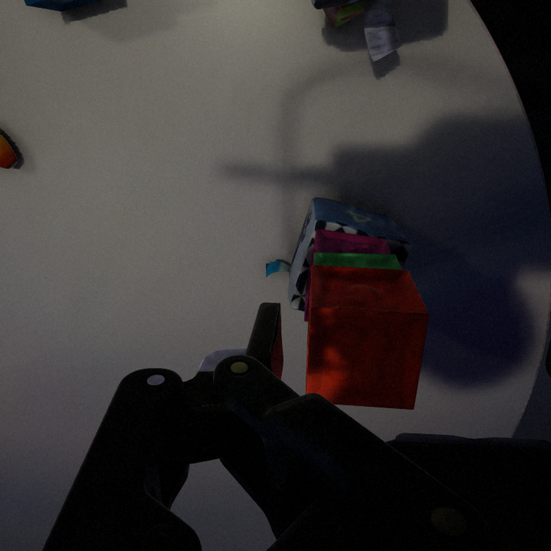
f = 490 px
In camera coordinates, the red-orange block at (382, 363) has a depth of 9.3 in.
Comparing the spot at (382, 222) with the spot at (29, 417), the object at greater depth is the spot at (29, 417).
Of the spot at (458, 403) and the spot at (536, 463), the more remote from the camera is the spot at (458, 403).
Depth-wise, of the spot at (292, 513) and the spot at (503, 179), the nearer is the spot at (292, 513).
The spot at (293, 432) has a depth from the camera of 3.5 in.
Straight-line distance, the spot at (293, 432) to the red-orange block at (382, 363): 6.1 in.
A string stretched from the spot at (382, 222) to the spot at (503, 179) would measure 4.7 in.
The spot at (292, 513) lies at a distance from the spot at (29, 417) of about 22.5 in.
